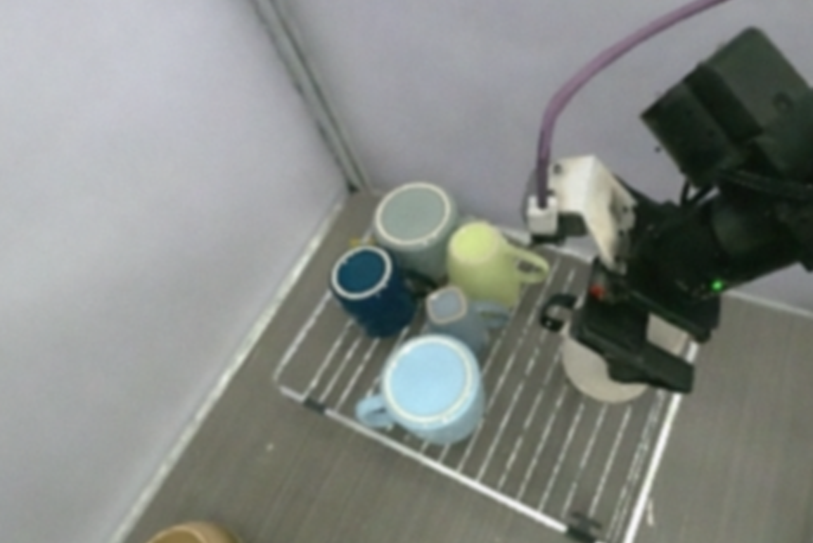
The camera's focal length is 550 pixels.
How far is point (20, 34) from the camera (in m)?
0.448
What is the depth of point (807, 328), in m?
0.645
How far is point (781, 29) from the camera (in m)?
0.444
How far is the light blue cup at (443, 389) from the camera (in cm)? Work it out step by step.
Real size ≈ 11.0 cm
Opposite edges: (382, 373), (485, 401)
Size in the image = √((485 - 382)² + (401 - 373)²) = 107 px
Depth = focal length × real size / size in the image = 550 × 11.0 / 107 = 56.5 cm
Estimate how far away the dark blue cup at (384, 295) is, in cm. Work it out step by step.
Real size ≈ 11.3 cm
Opposite edges: (337, 258), (412, 317)
Size in the image = √((412 - 337)² + (317 - 258)²) = 95 px
Depth = focal length × real size / size in the image = 550 × 11.3 / 95 = 65.4 cm
